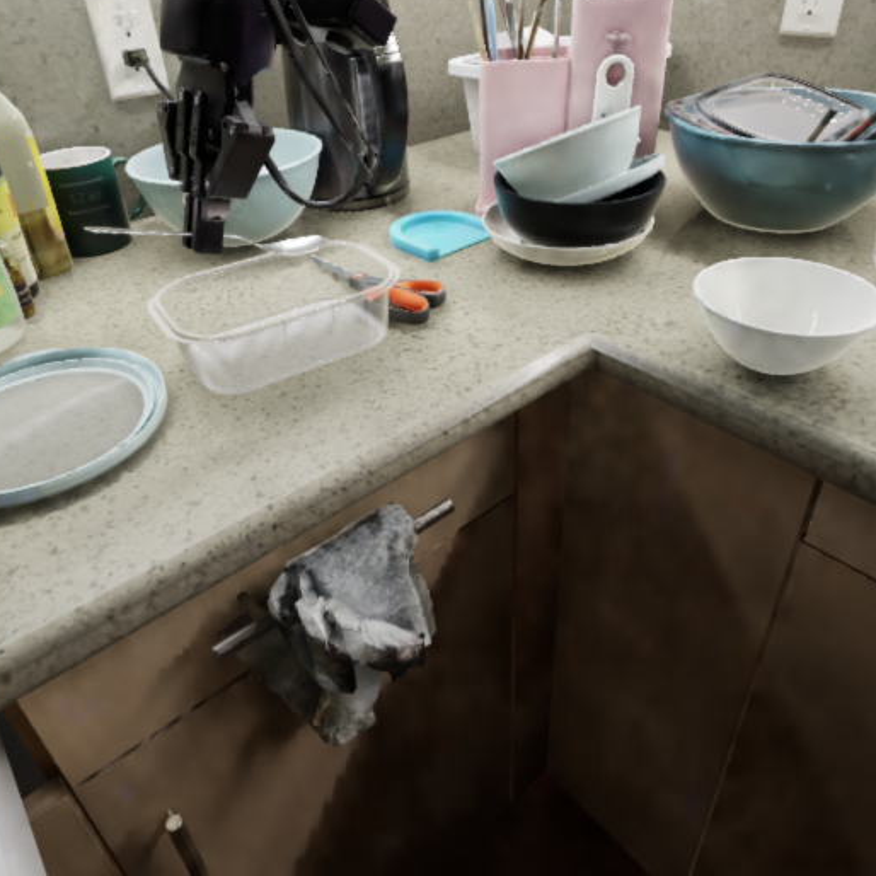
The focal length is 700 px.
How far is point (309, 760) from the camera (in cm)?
63.0
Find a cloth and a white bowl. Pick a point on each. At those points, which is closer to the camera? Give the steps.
Cloth: at (362, 564), depth ≈ 49.6 cm
White bowl: at (801, 305), depth ≈ 55.6 cm
Depths: 49.6 < 55.6
Closer to the camera: cloth
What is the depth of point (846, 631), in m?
0.538
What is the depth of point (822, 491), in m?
0.507
